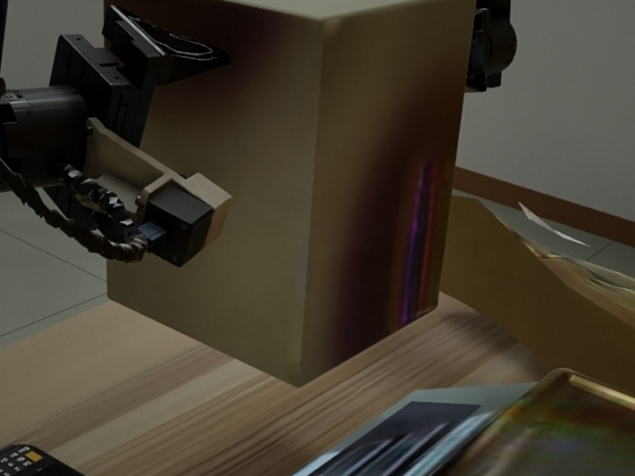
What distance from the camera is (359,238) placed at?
696 millimetres

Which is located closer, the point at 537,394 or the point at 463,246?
the point at 537,394

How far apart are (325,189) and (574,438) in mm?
258

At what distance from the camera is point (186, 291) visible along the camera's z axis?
2.403 feet

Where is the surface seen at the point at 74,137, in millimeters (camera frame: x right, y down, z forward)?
(-136, -56, 582)

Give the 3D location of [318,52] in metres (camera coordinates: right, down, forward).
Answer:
(0.001, -0.108, 0.607)

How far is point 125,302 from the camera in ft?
2.552

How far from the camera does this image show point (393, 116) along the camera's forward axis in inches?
27.02

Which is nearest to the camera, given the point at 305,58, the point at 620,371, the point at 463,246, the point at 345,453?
the point at 305,58

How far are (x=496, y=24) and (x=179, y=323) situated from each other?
1.310 ft

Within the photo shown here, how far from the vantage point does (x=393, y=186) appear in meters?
0.712

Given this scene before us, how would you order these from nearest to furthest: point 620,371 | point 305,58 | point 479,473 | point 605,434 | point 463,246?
1. point 305,58
2. point 479,473
3. point 605,434
4. point 620,371
5. point 463,246

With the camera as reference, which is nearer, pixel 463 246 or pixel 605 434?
pixel 605 434

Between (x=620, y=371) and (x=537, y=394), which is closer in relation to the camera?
(x=537, y=394)

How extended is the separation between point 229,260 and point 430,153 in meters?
0.163

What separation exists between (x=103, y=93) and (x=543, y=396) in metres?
0.399

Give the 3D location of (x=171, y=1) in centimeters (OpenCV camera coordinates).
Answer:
(-9.4, -15.2, 66.7)

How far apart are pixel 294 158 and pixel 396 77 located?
0.306 feet

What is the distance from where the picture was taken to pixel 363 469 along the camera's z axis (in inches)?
29.43

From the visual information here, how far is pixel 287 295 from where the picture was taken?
0.673 meters

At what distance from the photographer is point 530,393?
2.538 ft

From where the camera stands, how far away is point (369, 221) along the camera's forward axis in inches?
27.56

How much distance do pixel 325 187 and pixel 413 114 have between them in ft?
0.323
